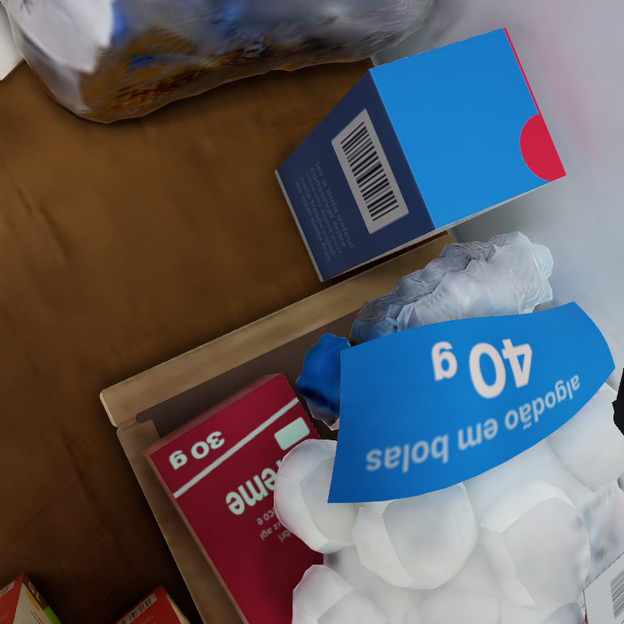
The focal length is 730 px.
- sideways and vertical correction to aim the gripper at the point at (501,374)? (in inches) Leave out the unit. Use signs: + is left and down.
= [-1.9, 1.8]
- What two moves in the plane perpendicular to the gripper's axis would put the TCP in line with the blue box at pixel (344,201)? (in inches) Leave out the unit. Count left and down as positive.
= [-0.5, 0.9]
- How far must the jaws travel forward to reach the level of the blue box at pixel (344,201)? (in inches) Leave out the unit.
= 6.6
